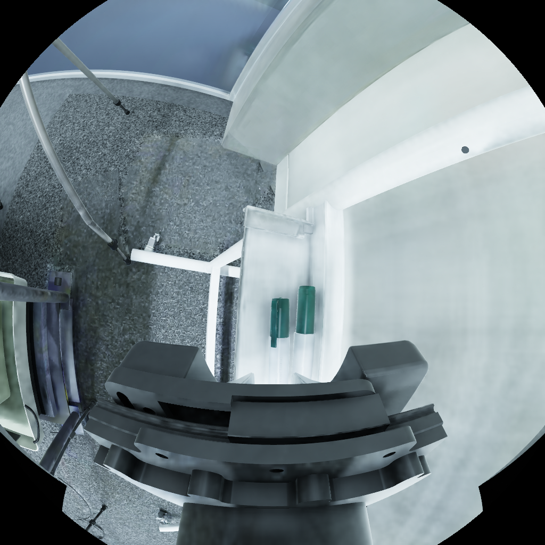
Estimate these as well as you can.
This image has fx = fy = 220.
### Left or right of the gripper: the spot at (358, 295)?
right

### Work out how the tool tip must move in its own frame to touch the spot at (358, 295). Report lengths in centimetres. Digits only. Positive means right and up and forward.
21.2, -12.6, 34.5

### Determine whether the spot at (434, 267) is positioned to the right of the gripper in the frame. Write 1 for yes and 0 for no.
1

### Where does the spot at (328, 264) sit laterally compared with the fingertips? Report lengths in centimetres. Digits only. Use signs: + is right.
4.9

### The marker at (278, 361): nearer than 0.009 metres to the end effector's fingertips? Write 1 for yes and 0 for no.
0

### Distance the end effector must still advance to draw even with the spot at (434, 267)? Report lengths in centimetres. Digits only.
21.4

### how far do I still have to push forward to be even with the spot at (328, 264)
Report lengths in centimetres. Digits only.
7.3

